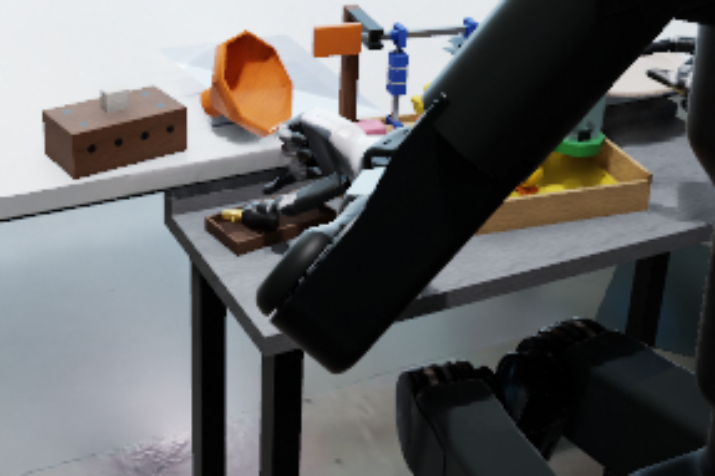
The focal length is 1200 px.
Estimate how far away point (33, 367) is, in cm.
214.5
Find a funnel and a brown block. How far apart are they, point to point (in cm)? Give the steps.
Funnel: pixel (240, 98), depth: about 137.6 cm
Brown block: pixel (148, 130), depth: about 124.7 cm
Gap in the image plane: about 9.1 cm
Depth gap = 137.6 - 124.7 = 12.9 cm
Total distance = sqrt(gap in the image plane^2 + depth gap^2) = sqrt(9.1^2 + 12.9^2) = 15.8 cm
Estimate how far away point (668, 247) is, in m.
1.29
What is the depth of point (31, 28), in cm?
161.6
